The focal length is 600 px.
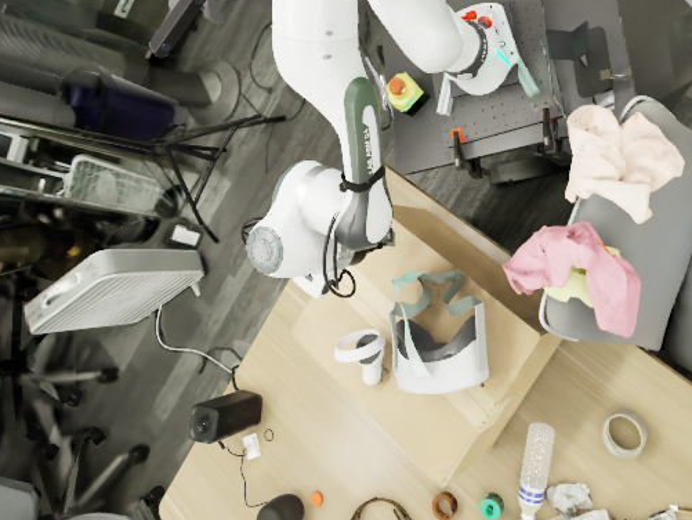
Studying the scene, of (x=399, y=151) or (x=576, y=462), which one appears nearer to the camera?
(x=576, y=462)

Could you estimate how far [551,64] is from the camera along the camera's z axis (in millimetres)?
1265

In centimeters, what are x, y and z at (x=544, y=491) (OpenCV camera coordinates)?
(44.3, 50.1, 135.3)

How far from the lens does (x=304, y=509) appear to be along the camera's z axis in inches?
67.36

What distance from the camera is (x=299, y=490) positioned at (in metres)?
1.729

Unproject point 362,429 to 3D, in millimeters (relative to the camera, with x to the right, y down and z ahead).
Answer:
(57, 415, 1620)

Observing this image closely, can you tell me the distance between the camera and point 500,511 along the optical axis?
1.389m

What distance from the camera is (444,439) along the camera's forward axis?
1208mm

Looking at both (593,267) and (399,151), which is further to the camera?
(399,151)

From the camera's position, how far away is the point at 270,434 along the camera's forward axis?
1.786 metres

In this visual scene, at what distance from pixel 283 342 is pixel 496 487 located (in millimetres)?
679

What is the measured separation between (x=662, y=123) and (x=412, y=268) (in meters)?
0.563

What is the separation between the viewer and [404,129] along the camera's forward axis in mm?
1503

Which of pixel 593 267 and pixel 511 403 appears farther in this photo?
pixel 511 403

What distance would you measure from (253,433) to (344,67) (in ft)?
4.227

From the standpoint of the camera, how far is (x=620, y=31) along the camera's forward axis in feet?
3.903

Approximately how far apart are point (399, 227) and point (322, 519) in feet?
2.766
